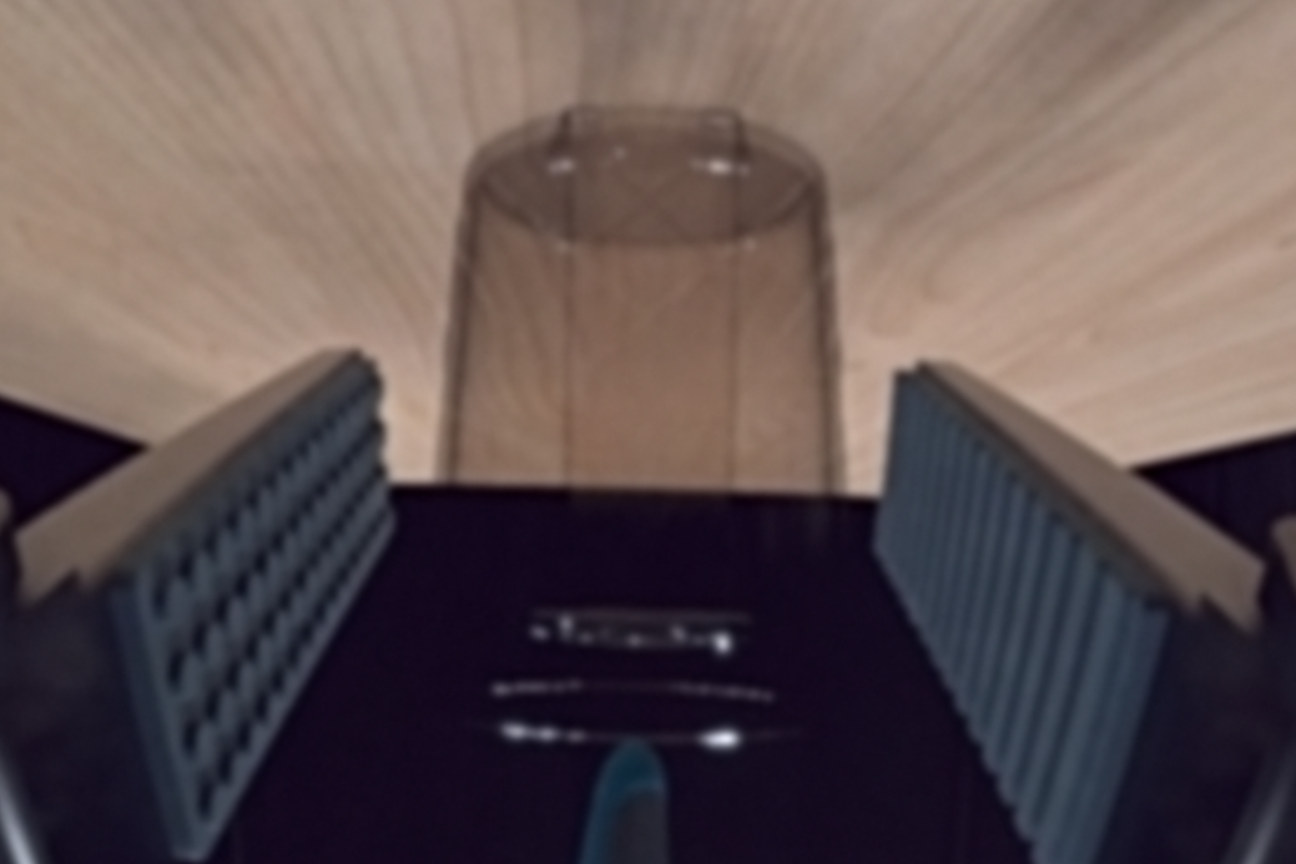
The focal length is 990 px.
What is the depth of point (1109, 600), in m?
0.05
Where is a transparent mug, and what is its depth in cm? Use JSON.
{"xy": [619, 389], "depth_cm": 11.6}
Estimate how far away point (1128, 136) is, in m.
0.14
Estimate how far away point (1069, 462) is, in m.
0.07
